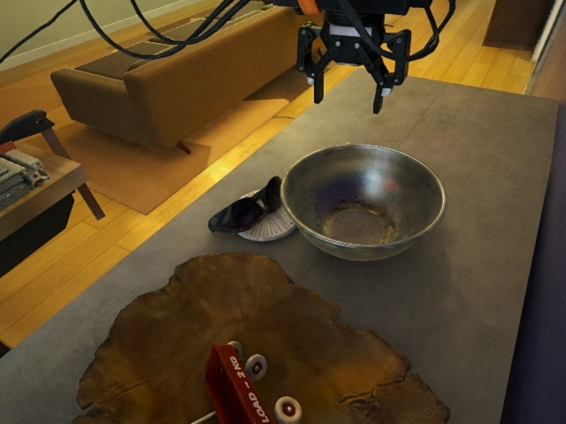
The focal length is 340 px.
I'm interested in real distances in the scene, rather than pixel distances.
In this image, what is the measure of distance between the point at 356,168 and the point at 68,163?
484mm

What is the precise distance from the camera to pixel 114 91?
1797mm

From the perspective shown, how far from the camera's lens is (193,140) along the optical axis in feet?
7.01

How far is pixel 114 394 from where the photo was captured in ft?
0.94

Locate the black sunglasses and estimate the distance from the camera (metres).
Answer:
(237,217), 0.458 metres

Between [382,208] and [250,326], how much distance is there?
0.25 m

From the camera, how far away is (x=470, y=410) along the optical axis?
0.30 meters

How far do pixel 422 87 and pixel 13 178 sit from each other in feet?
2.61

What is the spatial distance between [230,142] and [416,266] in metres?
1.80

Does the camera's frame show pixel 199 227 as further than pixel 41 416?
Yes

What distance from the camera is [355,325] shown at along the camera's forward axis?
14.37 inches

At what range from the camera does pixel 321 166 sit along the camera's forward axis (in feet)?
1.61

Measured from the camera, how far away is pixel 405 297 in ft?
1.27

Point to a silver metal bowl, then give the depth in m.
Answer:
[350, 204], 0.500 m

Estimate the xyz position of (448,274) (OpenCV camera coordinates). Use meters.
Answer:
(0.196, 0.074, 0.404)

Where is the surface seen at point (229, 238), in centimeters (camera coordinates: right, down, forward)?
(-7.4, 3.7, 47.0)

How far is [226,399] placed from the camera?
0.30m

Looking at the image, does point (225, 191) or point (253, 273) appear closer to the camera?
point (253, 273)

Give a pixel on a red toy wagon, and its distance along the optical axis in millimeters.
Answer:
(221, 383), 310 millimeters

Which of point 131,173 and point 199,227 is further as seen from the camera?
point 131,173
